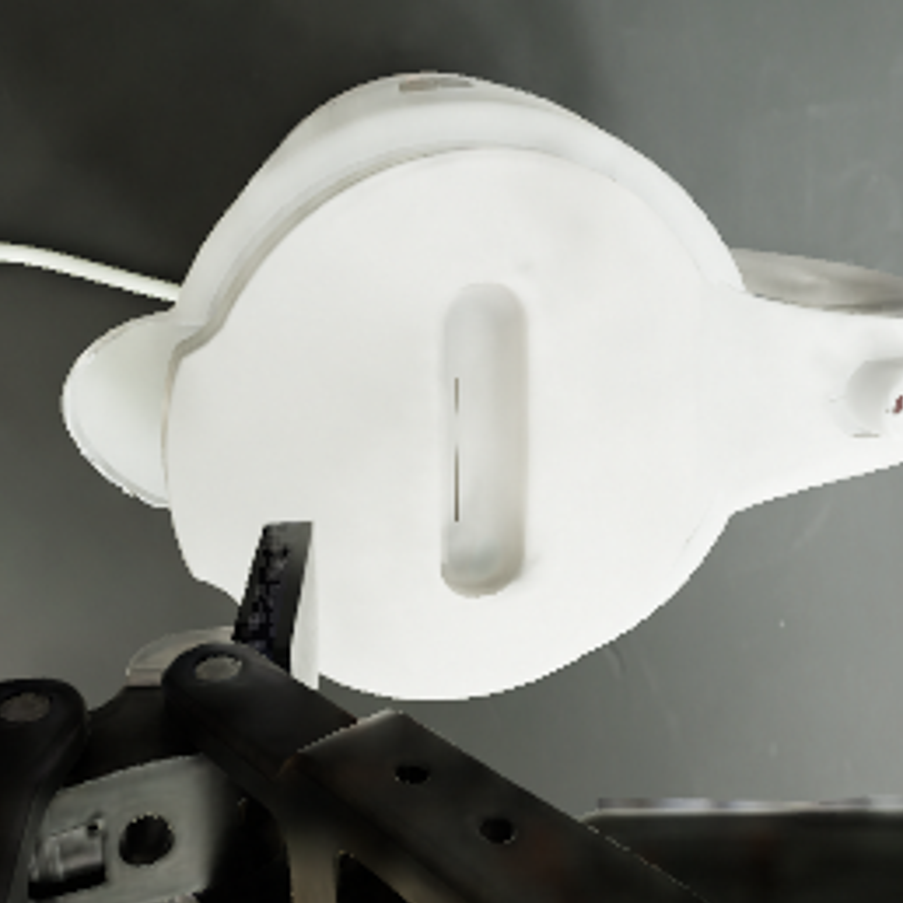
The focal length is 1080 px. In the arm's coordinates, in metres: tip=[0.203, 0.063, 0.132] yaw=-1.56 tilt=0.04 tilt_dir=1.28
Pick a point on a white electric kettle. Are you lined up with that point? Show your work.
White electric kettle: at (449, 383)
Spot straight below the gripper: (564, 462)
Error right in the image ≈ -0.022 m
Error up in the image ≈ 0.014 m
Image right, in the arm's axes = (cos(yaw), sin(yaw)) = (cos(-1.56), sin(-1.56)) = (0.011, -1.000)
Image up, in the arm's axes = (-sin(yaw), cos(yaw)) = (1.000, 0.011)
Move = error right * image right + error up * image up = -0.022 * (0.011, -1.000) + 0.014 * (1.000, 0.011) = (0.014, 0.022) m
Target = tip + move = (0.203, 0.063) + (0.014, 0.022) = (0.217, 0.085) m
Length of the move = sqrt(0.014^2 + 0.022^2) = 0.026 m
Lined up (within 0.02 m)? 0.026 >= 0.02, so no
